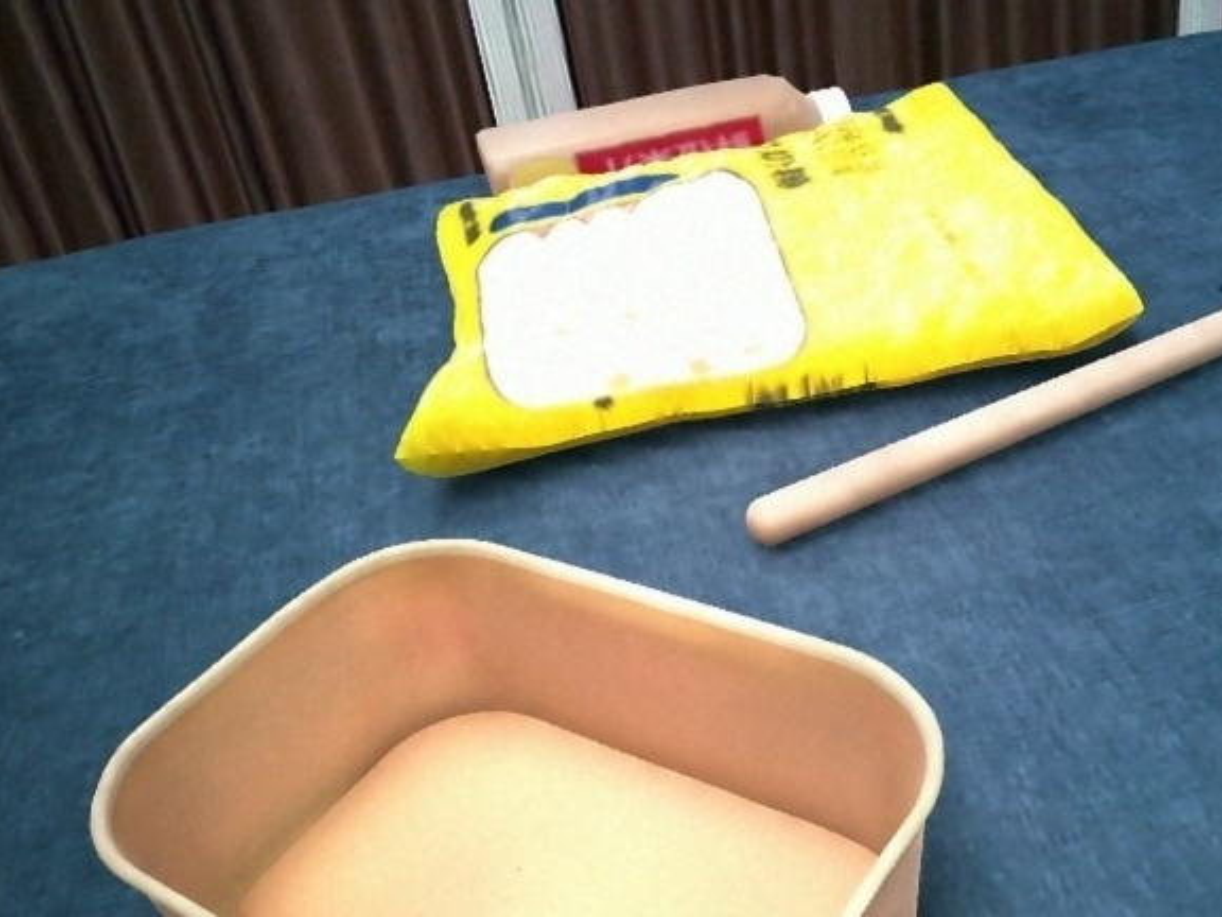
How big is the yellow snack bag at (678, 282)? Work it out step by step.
Real size ≈ 22.2 cm
Opposite edges: (454, 327), (1064, 206)
Apparent size = √((1064 − 454)² + (327 − 206)²) = 622 px
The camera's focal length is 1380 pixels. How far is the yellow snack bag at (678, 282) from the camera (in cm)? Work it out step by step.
Distance from the camera = focal length × real size / apparent size = 1380 × 22.2 / 622 = 49.3 cm
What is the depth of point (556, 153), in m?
0.58
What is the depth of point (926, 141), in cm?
54.3
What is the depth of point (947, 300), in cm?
48.0
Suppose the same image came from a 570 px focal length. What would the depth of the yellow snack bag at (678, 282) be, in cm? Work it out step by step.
Distance from the camera = focal length × real size / apparent size = 570 × 22.2 / 622 = 20.3 cm
